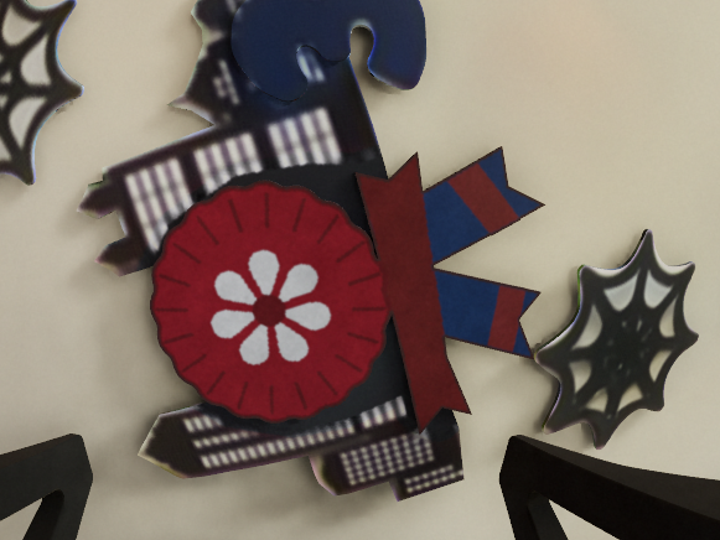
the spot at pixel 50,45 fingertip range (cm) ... 11.4
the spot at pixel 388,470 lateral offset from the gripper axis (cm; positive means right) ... +2.4
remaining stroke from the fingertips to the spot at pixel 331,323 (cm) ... 1.3
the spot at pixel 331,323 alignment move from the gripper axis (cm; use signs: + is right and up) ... +0.8, +3.2
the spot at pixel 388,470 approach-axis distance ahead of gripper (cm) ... 1.1
